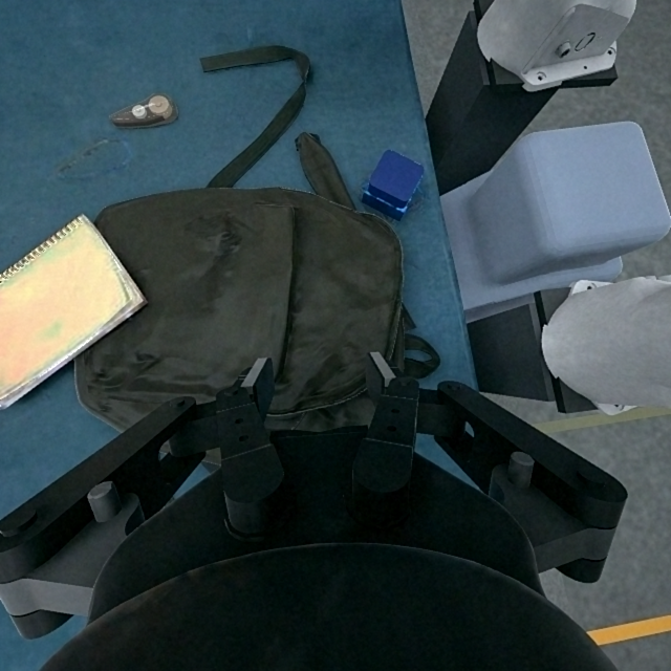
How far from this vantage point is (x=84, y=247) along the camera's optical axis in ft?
1.118

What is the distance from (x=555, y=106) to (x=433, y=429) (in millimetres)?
2006

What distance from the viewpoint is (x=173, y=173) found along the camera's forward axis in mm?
388

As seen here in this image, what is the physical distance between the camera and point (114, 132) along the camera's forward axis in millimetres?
391

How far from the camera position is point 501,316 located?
0.451 m

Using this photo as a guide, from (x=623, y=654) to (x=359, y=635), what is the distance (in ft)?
6.337

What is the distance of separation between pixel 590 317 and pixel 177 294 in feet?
1.660

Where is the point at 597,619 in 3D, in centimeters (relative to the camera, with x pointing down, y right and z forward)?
(110.5, 101.9, 105.4)

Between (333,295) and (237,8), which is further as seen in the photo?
(237,8)

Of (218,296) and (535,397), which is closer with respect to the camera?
(218,296)

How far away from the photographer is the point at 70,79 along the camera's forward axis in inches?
15.70

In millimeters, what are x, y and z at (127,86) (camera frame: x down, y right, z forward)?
(-369, -309, 401)

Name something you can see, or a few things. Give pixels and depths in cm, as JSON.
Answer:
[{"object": "blue box", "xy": [391, 177], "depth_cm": 35.7}, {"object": "correction tape dispenser", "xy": [132, 114], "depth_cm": 38.0}, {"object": "spiral notebook", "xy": [35, 298], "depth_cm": 33.5}]

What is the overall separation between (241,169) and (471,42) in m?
0.444

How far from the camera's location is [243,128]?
402 millimetres

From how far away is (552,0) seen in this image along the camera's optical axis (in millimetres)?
350

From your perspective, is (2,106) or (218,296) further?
(2,106)

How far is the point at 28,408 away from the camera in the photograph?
1.116ft
